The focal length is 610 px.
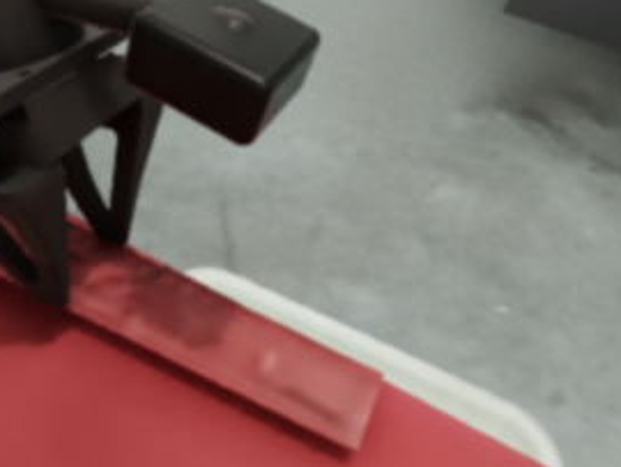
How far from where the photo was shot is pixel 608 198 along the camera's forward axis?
5.717ft

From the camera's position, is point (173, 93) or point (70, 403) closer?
point (173, 93)

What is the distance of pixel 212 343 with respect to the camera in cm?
24.7

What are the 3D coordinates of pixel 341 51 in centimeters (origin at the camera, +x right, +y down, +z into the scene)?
(10.4, -63.5, 206.1)

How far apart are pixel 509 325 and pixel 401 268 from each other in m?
0.245

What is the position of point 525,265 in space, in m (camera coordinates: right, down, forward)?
(0.492, 0.065, 1.464)

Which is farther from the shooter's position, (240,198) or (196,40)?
(240,198)

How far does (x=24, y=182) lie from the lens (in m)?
0.179

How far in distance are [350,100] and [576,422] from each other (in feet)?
3.468

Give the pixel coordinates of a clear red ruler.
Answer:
[159, 309]

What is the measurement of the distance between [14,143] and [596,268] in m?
1.542

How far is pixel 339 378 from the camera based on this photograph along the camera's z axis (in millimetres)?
250

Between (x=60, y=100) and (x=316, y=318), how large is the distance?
0.645 meters

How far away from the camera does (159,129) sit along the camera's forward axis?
5.025 ft

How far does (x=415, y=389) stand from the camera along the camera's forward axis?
2.544ft

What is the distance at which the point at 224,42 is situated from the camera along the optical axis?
151 mm

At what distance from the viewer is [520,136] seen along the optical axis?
6.203 feet

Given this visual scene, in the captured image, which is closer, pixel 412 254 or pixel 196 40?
pixel 196 40
